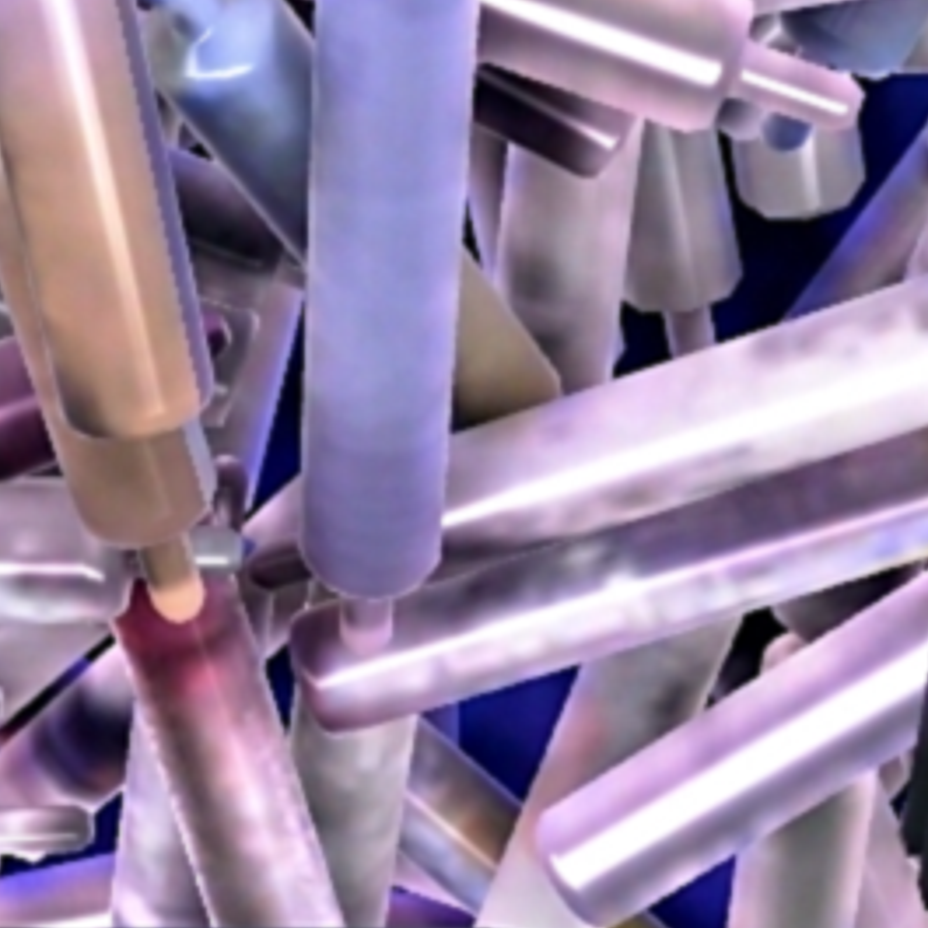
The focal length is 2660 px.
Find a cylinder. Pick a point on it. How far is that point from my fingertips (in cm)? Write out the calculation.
Where the fingertips would meet: at (186, 716), depth ~ 14.6 cm
Cylinder: at (495, 467), depth ~ 20.4 cm
Forward = object depth - fingertip depth = 20.4 - 14.6 = 5.8 cm
Right of the fingertips ~ 2.3 cm
Down from the fingertips ~ -0.7 cm
Distance = sqrt(forward**2 + right**2 + down**2) = sqrt(5.8**2 + 2.3**2 + (-0.7)**2) = 6.3 cm
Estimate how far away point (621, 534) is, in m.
0.21
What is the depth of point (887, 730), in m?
0.21
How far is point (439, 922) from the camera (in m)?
0.26
